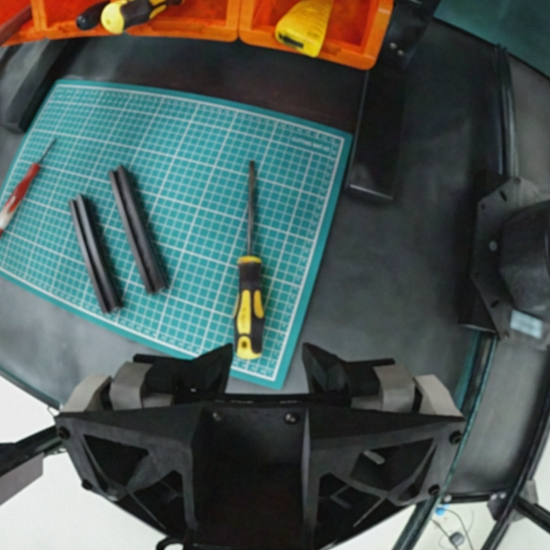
[request] How far off is the surface at (203, 174) from the yellow utility knife near (310, 18) (cm)? Use a full sentence.
[reply] The direct distance between the yellow utility knife near (310, 18) and the surface at (203, 174) works out to 20.5 cm.
[request] Find the distance between the yellow utility knife near (310, 18) and the camera. Use cm. Use a full sentence.
[reply] The distance from the camera to the yellow utility knife near (310, 18) is 17.9 cm.
[request] What depth does the camera see the surface at (17, 190) at (cm)? Use a full sentence.
[reply] The surface at (17, 190) has a depth from the camera of 31.5 cm.
[request] How far into the scene is the surface at (187, 471), counting from the camera (cm)? Tell me briefly.
[reply] The surface at (187, 471) sits 7.3 cm from the camera.
[request] Give the depth of the surface at (372, 96) relative to the camera. Use cm. Use a full sentence.
[reply] From where the picture was taken, the surface at (372, 96) is about 33.2 cm away.
[request] Give me the depth of the surface at (416, 365). Use cm. Use a full sentence.
[reply] The distance between the lens and the surface at (416, 365) is 32.9 cm.
